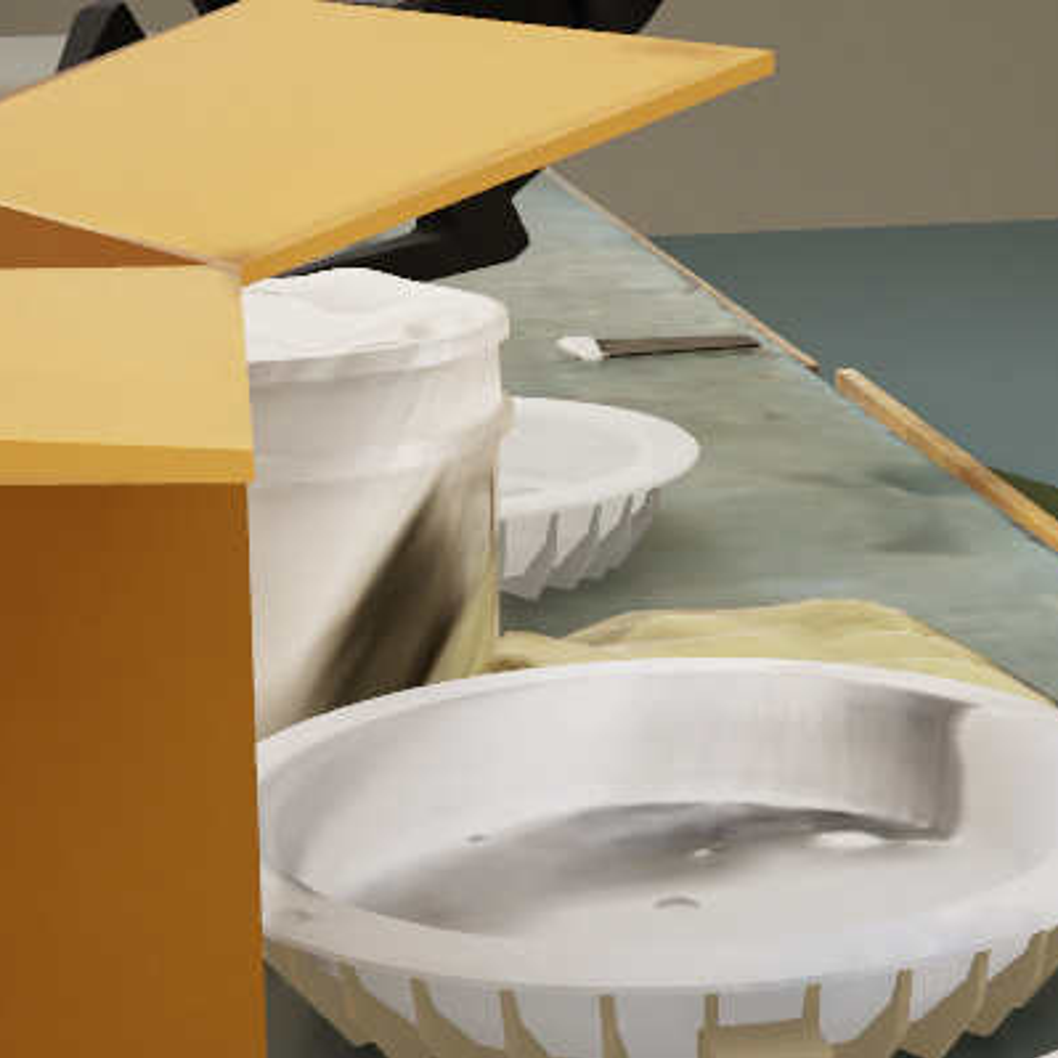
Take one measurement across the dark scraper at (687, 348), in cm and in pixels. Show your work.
Physical size ≈ 7.7 cm
Edges: (567, 350), (760, 347)
Size in the image = sqrt((760 - 567)^2 + (350 - 347)^2) = 193 px
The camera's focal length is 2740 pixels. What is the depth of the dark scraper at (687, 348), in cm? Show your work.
Depth = focal length * physical size / size in the image = 2740 * 7.7 / 193 = 109.3 cm
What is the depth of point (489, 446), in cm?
55.3
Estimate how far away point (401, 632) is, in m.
0.537
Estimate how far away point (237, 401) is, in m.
0.222
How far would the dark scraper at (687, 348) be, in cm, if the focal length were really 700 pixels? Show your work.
Depth = focal length * physical size / size in the image = 700 * 7.7 / 193 = 27.9 cm
